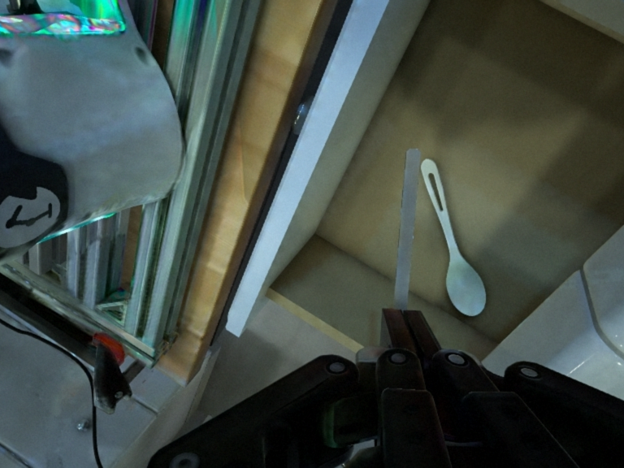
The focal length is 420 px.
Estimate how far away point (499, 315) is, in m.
0.40
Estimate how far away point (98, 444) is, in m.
1.27
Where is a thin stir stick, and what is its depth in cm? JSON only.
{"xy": [408, 218], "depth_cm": 15.5}
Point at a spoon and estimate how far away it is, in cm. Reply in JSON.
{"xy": [460, 284], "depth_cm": 39.3}
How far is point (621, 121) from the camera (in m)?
0.29
